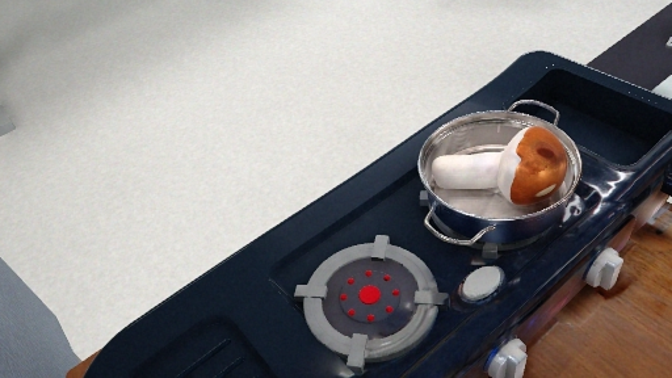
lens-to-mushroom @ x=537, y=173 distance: 32 centimeters
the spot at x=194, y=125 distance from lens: 173 centimeters
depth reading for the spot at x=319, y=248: 37 centimeters
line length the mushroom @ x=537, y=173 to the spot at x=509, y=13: 176 centimeters
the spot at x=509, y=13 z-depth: 191 centimeters
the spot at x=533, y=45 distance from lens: 176 centimeters
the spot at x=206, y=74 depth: 193 centimeters
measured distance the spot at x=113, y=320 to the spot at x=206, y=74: 98 centimeters
